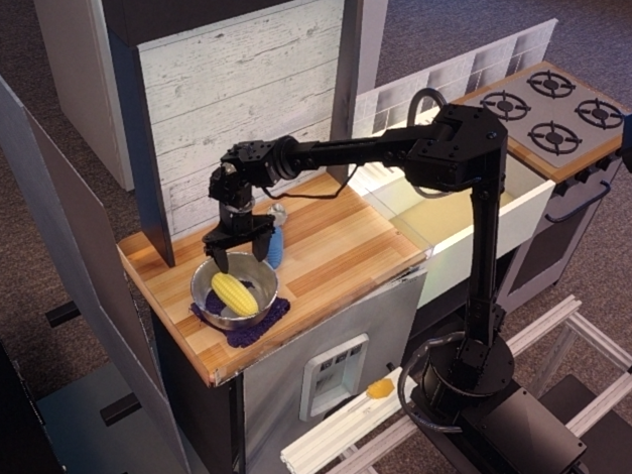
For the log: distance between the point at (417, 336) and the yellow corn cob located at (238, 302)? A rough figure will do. Approx. 29 in.
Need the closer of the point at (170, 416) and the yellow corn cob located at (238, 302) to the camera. The yellow corn cob located at (238, 302).
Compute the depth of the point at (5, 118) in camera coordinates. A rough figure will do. Approx. 37 in.
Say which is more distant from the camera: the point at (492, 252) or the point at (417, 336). The point at (417, 336).
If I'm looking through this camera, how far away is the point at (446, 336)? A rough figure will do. Approx. 30 in.
